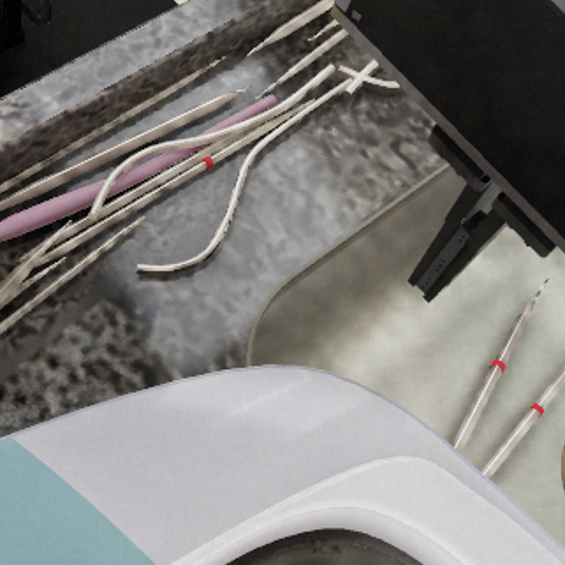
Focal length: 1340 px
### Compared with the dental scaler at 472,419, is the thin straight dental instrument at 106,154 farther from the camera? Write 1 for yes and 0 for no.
0

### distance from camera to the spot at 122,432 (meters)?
0.291 m

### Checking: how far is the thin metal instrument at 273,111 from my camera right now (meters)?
0.538 m

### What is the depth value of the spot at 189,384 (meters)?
0.301 m

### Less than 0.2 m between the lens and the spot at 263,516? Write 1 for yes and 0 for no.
0

